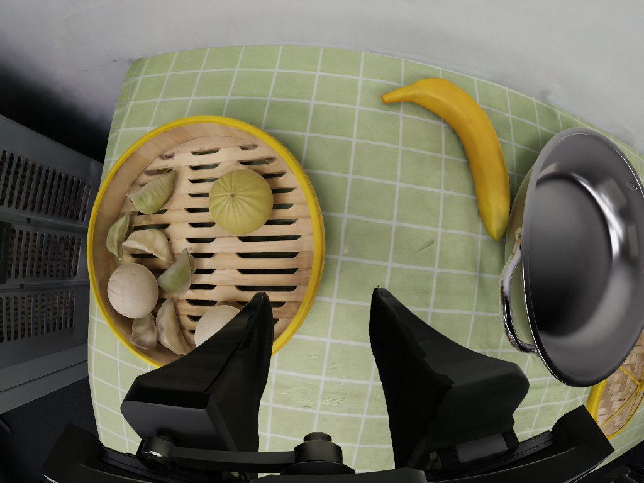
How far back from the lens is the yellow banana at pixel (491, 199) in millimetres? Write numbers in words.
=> Two hundred thirty-six millimetres
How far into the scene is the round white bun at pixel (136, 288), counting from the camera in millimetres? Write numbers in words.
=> Two hundred two millimetres
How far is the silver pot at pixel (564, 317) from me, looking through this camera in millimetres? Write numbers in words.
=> Two hundred fifty-five millimetres
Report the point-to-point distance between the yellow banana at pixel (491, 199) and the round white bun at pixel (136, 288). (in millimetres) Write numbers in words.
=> Three hundred twenty-five millimetres
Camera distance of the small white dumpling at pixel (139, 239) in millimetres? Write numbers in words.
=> Two hundred seventeen millimetres
